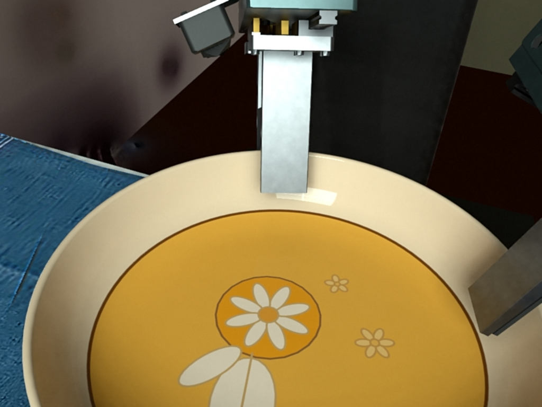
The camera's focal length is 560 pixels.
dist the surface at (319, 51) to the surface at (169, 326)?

I'd say 14.4 cm.

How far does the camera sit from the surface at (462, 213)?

Its depth is about 27.1 cm.

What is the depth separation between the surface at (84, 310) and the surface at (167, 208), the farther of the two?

Approximately 4.7 cm.

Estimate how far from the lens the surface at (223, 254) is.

That's 28.6 cm.

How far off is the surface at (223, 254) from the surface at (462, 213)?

They're about 11.9 cm apart.

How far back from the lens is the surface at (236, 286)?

Around 26.9 cm.

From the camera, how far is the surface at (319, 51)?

I'd estimate 26.5 cm.

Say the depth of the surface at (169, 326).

The depth is 24.9 cm.

